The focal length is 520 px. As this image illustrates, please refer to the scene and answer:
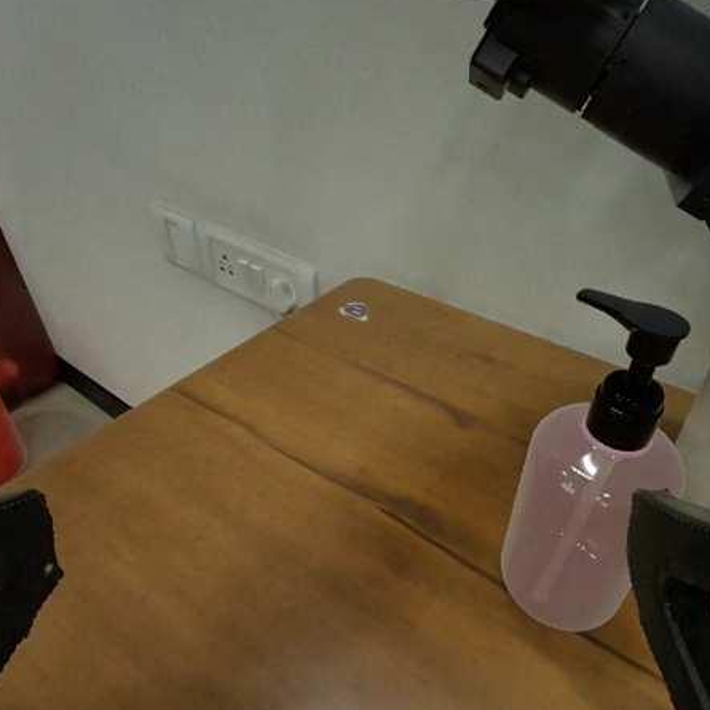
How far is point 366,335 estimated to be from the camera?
46.3cm

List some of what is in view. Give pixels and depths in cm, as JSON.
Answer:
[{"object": "pump", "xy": [626, 399], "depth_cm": 18.3}]

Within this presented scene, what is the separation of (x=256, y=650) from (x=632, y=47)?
0.314 m

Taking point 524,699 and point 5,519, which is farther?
point 524,699

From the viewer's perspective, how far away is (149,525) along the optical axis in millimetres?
313

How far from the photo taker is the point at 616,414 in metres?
0.186

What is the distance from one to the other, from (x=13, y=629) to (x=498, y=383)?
36.6 centimetres

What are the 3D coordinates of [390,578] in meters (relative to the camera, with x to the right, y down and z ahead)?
(0.020, 0.121, 0.277)

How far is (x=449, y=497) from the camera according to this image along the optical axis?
0.318m

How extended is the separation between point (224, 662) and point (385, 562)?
0.091m

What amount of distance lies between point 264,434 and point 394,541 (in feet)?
0.407

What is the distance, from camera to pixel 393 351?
443mm

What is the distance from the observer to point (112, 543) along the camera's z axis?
30.4cm

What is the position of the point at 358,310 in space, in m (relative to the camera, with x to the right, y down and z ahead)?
(0.006, -0.041, 0.497)

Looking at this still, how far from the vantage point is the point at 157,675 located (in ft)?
0.805

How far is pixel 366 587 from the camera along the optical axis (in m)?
0.273

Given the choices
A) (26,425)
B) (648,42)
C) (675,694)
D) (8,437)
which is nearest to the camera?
(675,694)

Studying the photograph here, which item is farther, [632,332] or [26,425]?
[26,425]
